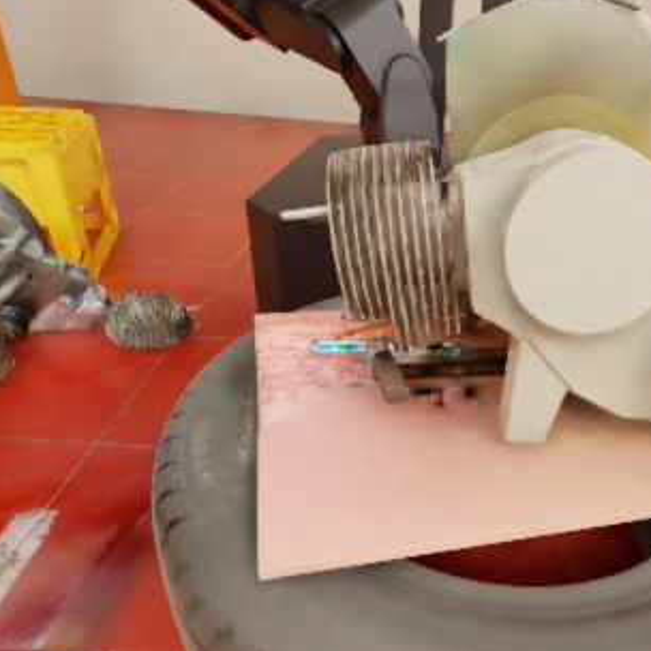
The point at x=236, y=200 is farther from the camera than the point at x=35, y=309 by 697 millimetres.
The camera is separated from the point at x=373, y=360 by 540 millimetres.
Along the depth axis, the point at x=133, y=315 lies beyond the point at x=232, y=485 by 641 millimetres.
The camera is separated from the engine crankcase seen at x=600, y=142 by 367 millimetres.
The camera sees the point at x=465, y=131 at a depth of 461 millimetres.
